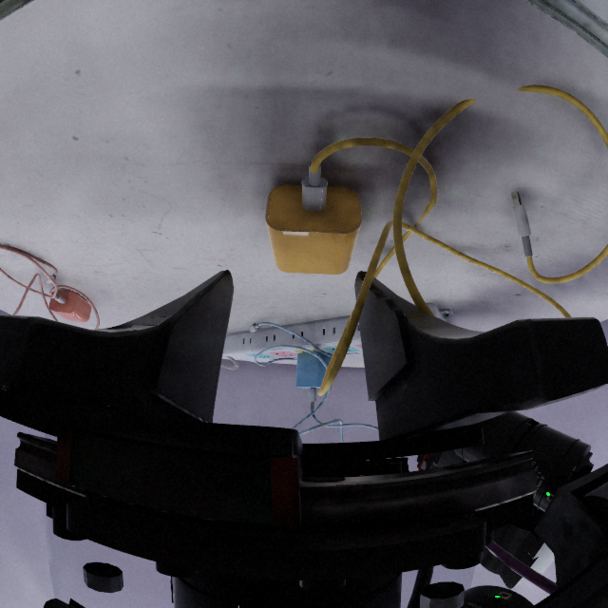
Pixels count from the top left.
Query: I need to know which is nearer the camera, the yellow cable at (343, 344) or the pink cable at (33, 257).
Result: yellow cable
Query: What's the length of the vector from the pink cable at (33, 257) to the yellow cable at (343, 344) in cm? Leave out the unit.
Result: 28.5
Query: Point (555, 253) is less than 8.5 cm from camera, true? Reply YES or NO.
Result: NO
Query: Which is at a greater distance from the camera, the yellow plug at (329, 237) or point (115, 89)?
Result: yellow plug at (329, 237)
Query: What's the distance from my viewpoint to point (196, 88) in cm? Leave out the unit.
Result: 8.5
